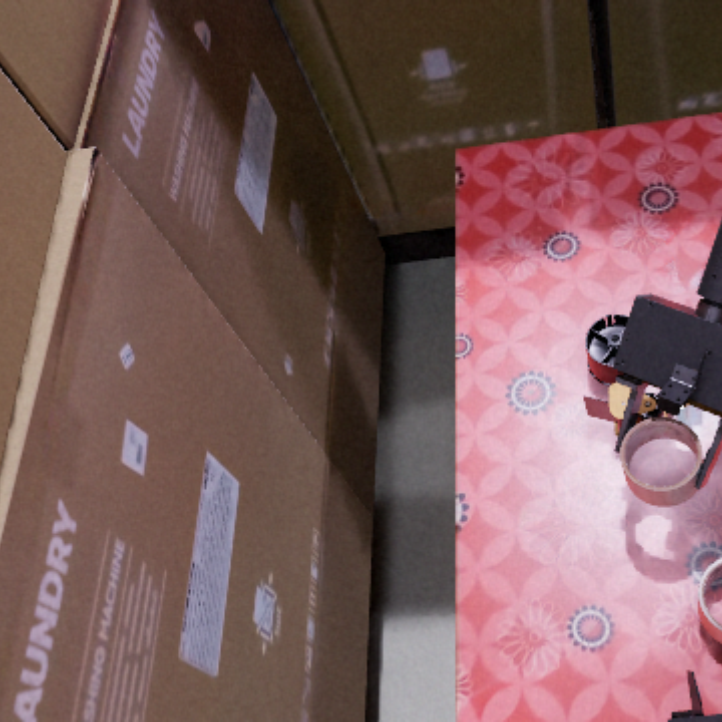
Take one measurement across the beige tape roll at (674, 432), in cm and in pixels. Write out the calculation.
True size ≈ 9.6 cm
Edges: (661, 417), (661, 507)
Size in pixels = 507 − 417 = 90 px
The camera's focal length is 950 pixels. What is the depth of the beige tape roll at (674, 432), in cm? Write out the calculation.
Depth = focal length × true size / size in pixels = 950 × 9.6 / 90 = 101.3 cm
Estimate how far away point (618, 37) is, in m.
1.660
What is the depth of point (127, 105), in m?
1.068
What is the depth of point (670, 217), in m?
1.307
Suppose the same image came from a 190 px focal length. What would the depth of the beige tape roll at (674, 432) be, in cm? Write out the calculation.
Depth = focal length × true size / size in pixels = 190 × 9.6 / 90 = 20.3 cm
